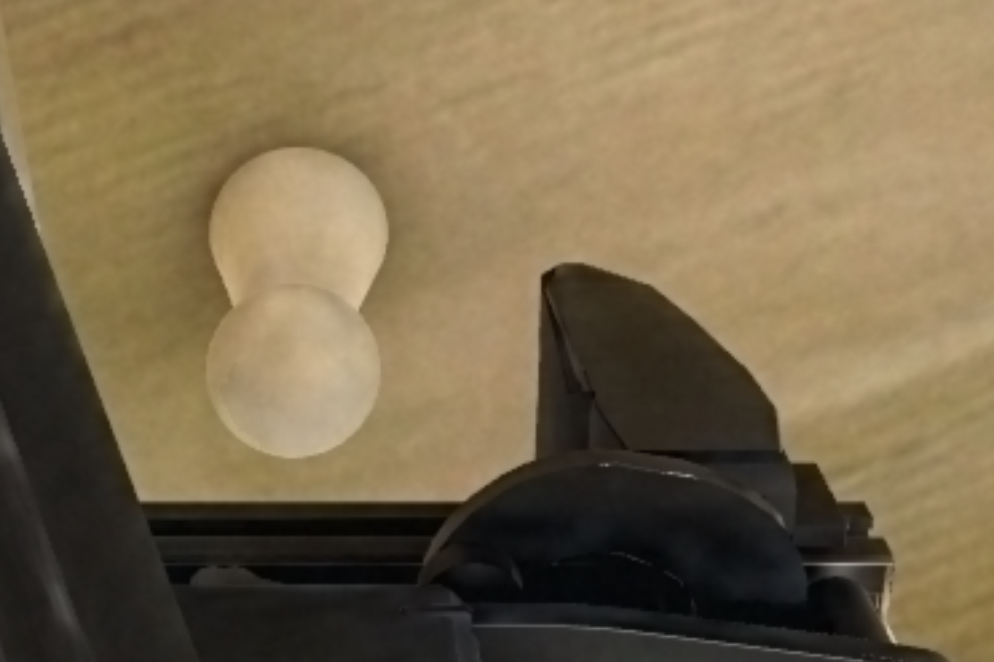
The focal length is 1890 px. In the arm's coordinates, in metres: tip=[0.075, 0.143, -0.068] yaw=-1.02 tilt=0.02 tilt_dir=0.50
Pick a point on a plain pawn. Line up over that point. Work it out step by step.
Plain pawn: pixel (277, 376)
Where the gripper would land: (299, 317)
Offset right in the image: about -0.003 m
Offset up in the image: about -0.005 m
Image right, in the arm's axes = (cos(yaw), sin(yaw)) = (cos(-1.02), sin(-1.02)) = (0.523, -0.852)
Image up, in the arm's axes = (-sin(yaw), cos(yaw)) = (0.852, 0.523)
Move = offset right * image right + offset up * image up = -0.003 * (0.523, -0.852) + (-0.005) * (0.852, 0.523) = (-0.006, 0.000) m
New position = tip + move = (0.075, 0.143) + (-0.006, 0.000) = (0.069, 0.143) m
Distance to move = sqrt((-0.006)^2 + 0.000^2) = 0.006 m
Lined up before the move (within 0.02 m)? 0.006 < 0.02, so yes
